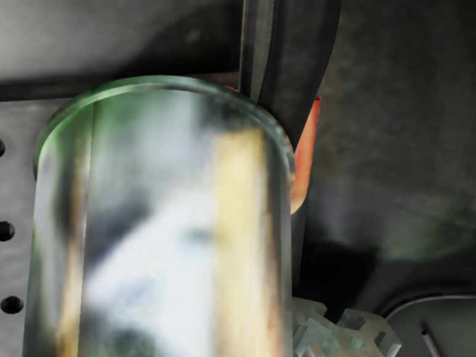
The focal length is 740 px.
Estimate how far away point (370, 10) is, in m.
0.21
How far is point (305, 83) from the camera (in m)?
0.17
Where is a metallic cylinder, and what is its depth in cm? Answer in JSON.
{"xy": [135, 338], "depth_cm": 13.1}
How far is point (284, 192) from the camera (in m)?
0.17
